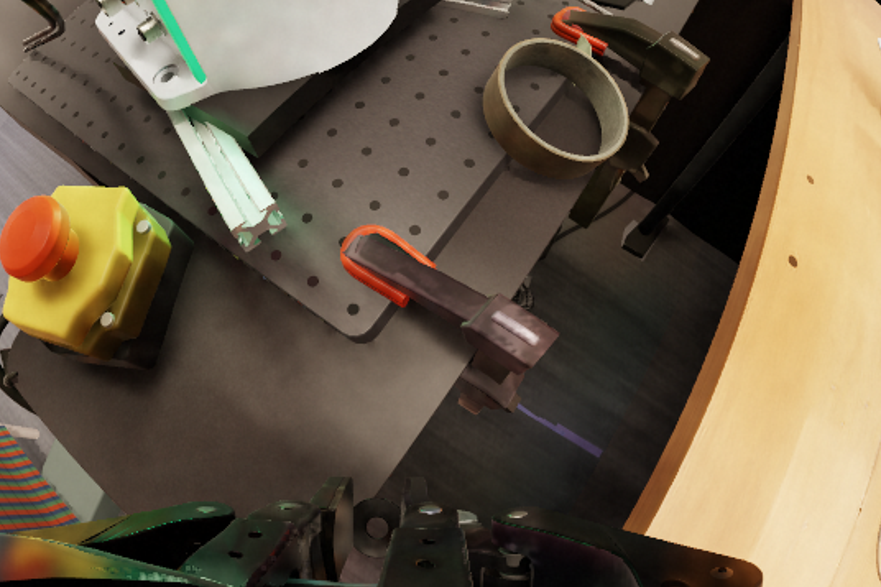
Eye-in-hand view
**Left of the end effector or right of it, where's the tape roll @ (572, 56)?**
right

**How far are the pincers' tips from the stop button @ (125, 291)?**
around 15.4 cm

**Moving forward 20 cm along where it's aimed, does the hand stay short of the tape roll?**
no

**gripper cam: up or down to line up with the tape roll?**
up

